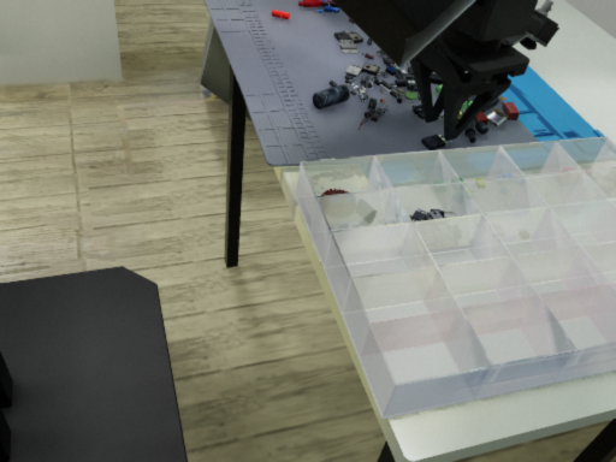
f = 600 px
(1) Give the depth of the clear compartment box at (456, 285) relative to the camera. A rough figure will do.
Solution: 48 centimetres
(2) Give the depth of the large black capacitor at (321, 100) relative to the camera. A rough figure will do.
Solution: 65 centimetres
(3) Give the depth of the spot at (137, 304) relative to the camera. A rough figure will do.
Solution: 117 centimetres
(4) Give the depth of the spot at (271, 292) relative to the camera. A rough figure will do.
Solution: 155 centimetres
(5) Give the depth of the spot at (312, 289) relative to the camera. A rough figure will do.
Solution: 158 centimetres
